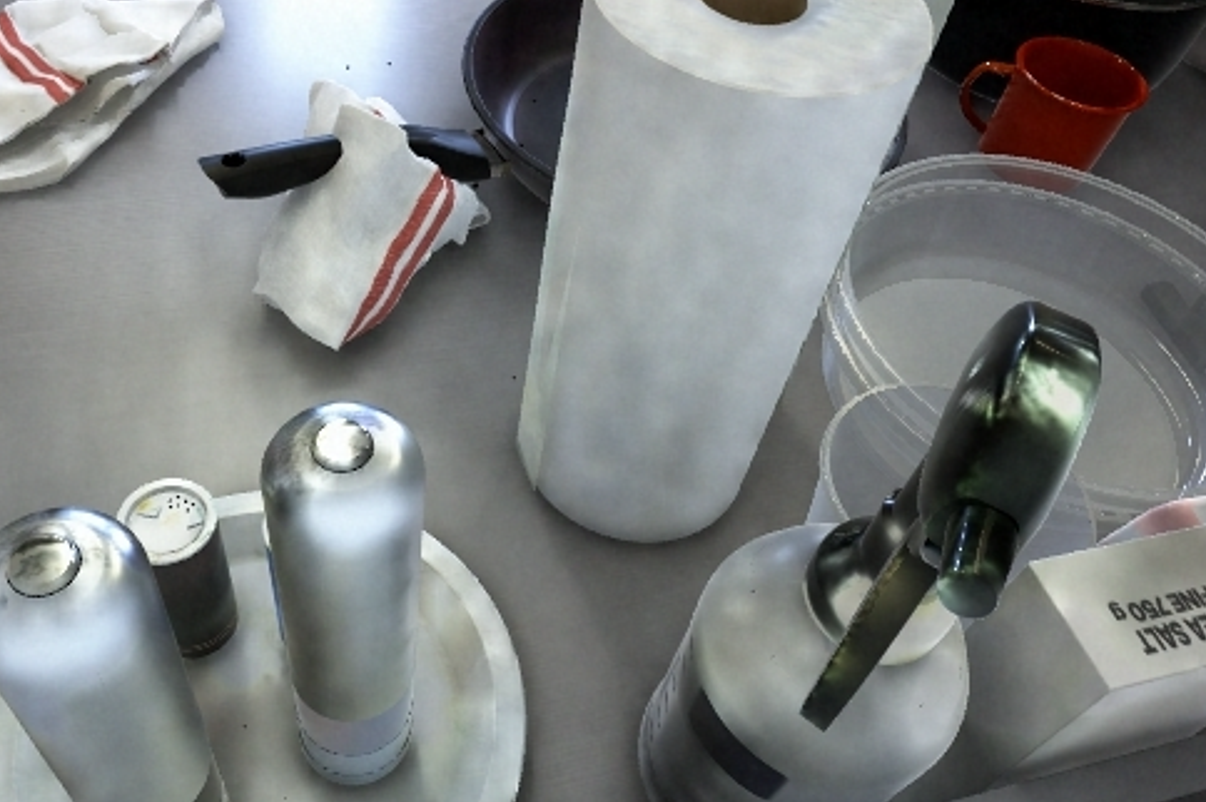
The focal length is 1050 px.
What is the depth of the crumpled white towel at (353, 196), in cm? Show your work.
Real size: about 12.5 cm
Opposite edges: (253, 291), (408, 145)
Size in the image = sqrt((408 - 253)^2 + (291 - 145)^2) = 213 px
Distance = focal length * real size / size in the image = 1050 * 12.5 / 213 = 61.6 cm
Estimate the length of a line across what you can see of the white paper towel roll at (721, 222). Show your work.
Real size: about 12.4 cm
Opposite edges: (558, 153), (836, 272)
Size in the image = sqrt((836 - 558)^2 + (272 - 153)^2) = 302 px
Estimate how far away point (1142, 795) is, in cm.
38.6
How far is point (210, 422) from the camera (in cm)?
57.7
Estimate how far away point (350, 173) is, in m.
0.608
